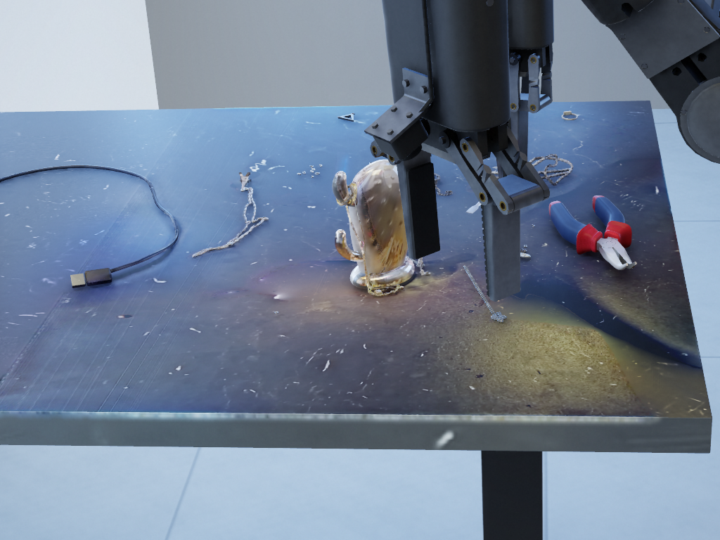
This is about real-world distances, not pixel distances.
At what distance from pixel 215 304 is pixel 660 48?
0.53m

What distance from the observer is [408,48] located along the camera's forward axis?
2.890ft

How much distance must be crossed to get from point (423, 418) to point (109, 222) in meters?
0.49

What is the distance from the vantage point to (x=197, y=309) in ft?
4.30

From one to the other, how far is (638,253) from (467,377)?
0.27m

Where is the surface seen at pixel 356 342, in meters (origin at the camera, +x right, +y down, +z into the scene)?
(-0.003, 0.061, 1.239)

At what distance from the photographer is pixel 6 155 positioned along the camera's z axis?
166.8cm

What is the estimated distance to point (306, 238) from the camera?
142.7cm

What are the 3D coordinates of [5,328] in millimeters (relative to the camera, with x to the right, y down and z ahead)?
(-312, 52, 1298)

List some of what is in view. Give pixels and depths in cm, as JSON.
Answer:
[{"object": "black usb cable", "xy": [105, 275], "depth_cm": 136.2}, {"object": "silver necklace", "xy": [250, 193], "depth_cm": 152.4}, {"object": "silver rope chain", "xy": [567, 171], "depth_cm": 152.2}, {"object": "gold necklace", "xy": [377, 293], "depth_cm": 130.9}]

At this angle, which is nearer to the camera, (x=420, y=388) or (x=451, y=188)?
(x=420, y=388)

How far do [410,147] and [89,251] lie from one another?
627 mm

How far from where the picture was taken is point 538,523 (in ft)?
4.03

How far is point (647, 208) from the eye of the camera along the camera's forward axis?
4.735ft

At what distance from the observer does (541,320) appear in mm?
1255

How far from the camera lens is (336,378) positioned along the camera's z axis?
118.9 cm

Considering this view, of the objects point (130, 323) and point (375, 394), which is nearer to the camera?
point (375, 394)

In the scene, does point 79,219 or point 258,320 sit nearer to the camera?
point 258,320
